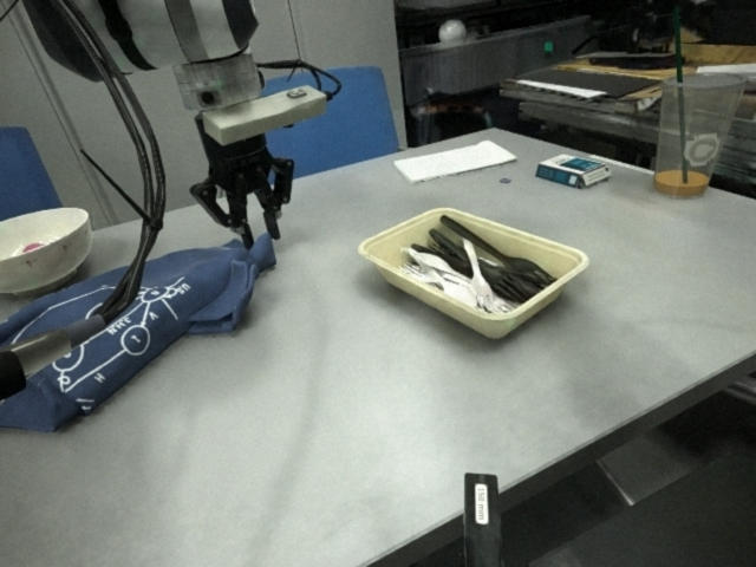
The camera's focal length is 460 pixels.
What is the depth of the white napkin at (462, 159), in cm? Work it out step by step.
Physical size ~ 21.7 cm
Edge pixels: (401, 173), (505, 150)
Size in pixels = sqrt((505 - 401)**2 + (173 - 150)**2) = 107 px
Distance from the camera = focal length * physical size / size in pixels = 460 * 21.7 / 107 = 93.3 cm
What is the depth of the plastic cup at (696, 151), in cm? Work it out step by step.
Physical size ~ 14.2 cm
Edge pixels: (692, 197), (702, 94)
Size in pixels = sqrt((702 - 692)**2 + (197 - 94)**2) = 103 px
Distance from the camera = focal length * physical size / size in pixels = 460 * 14.2 / 103 = 63.4 cm
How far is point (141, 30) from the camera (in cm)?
38.0
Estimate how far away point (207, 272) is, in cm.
53.0
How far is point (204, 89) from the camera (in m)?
0.491
